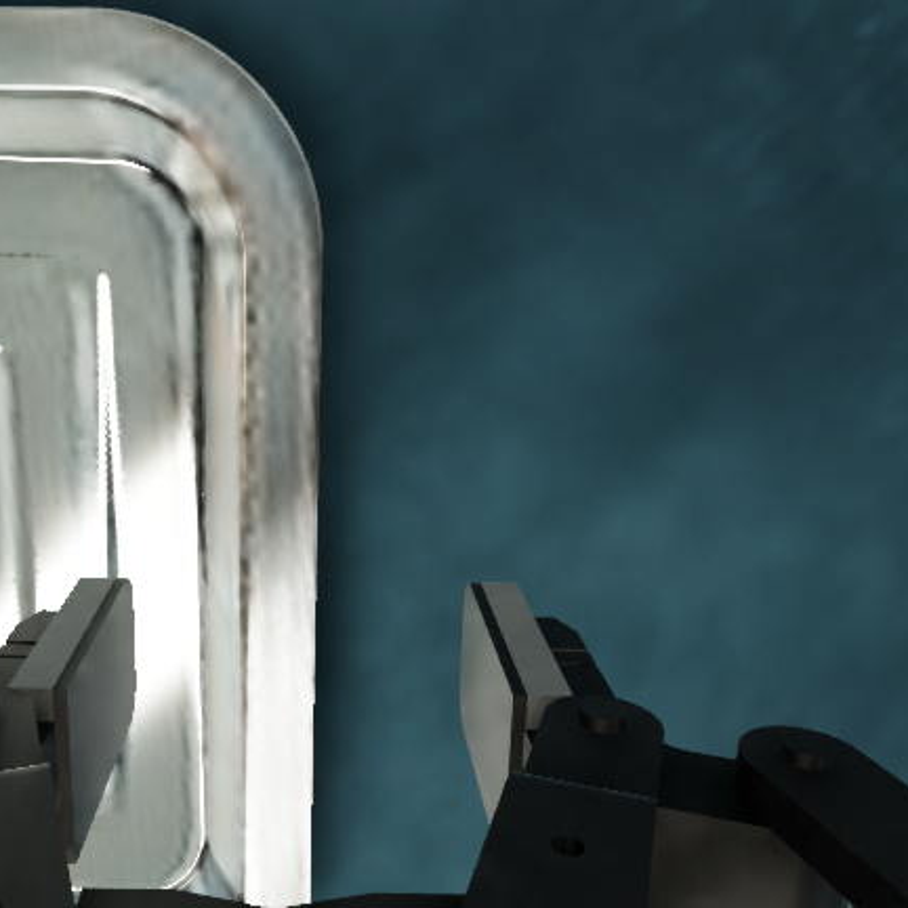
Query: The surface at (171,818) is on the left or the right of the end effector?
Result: left
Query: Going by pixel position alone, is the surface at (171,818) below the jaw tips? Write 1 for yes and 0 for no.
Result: 1
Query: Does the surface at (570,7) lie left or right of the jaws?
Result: right
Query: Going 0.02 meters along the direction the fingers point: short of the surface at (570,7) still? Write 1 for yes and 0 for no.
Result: 1
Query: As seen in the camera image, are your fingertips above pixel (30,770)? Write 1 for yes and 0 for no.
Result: 1
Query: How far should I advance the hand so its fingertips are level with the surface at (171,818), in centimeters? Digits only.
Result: 4.3
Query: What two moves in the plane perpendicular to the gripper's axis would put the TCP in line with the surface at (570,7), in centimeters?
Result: 4.2 right; 9.1 up
